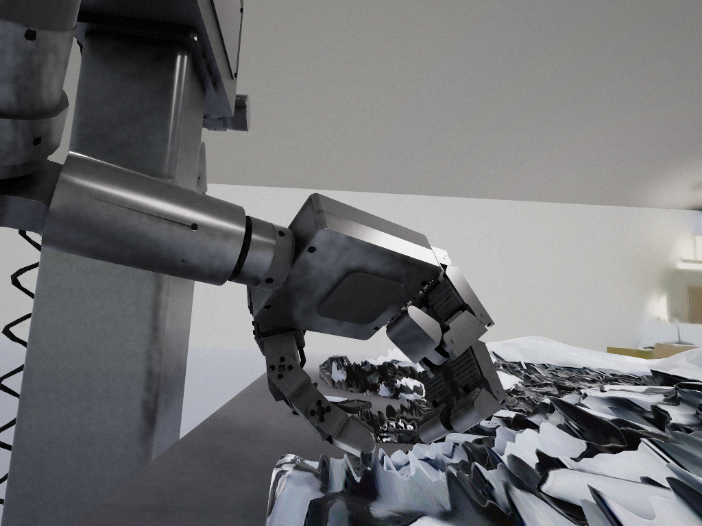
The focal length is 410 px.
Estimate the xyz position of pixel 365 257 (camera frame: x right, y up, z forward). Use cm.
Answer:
(0.9, 0.3, 25.7)

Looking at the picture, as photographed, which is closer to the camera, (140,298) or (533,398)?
(140,298)

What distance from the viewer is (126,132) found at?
48.0cm

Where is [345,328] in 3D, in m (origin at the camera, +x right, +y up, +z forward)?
(-0.004, -0.050, 0.313)

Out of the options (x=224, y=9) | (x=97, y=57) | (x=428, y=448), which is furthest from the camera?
(x=224, y=9)

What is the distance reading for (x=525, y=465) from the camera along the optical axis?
0.626 ft

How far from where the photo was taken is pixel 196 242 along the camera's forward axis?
213mm

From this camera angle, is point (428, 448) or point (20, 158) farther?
point (428, 448)

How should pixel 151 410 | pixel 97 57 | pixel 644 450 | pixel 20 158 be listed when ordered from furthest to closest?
pixel 97 57 > pixel 151 410 > pixel 644 450 > pixel 20 158

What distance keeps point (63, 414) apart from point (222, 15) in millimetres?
537

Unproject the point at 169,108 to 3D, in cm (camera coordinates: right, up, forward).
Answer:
(-21.9, 18.7, 49.1)

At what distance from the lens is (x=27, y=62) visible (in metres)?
0.146

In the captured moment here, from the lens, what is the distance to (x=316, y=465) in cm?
29.1

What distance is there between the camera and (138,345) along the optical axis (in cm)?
44.6

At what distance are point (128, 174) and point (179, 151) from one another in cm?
33.1

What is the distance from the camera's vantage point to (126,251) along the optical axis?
0.202m

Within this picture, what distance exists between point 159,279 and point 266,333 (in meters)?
0.217

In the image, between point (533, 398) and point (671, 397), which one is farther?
point (533, 398)

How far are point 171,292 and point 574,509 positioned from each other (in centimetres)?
44.1

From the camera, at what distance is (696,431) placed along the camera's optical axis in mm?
198

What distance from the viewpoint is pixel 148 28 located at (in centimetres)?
48.6

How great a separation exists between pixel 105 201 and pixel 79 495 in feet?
1.284

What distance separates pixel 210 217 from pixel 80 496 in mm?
392
